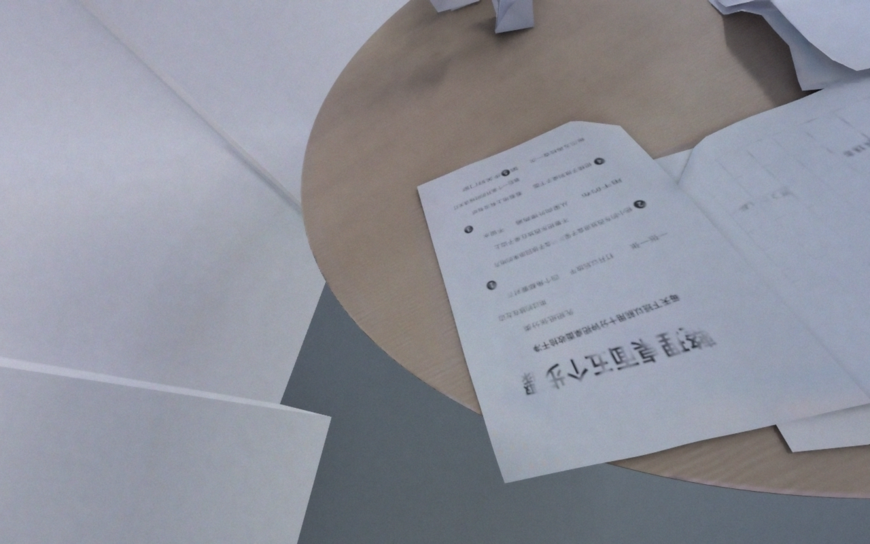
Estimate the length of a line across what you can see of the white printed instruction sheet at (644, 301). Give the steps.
True size ~ 27.5 cm
Edges: (595, 123), (685, 444)
Size in the image = sqrt((685 - 595)**2 + (444 - 123)**2) = 333 px
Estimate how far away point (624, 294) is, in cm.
24.0
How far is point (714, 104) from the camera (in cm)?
29.2
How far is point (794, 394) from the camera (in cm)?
18.5
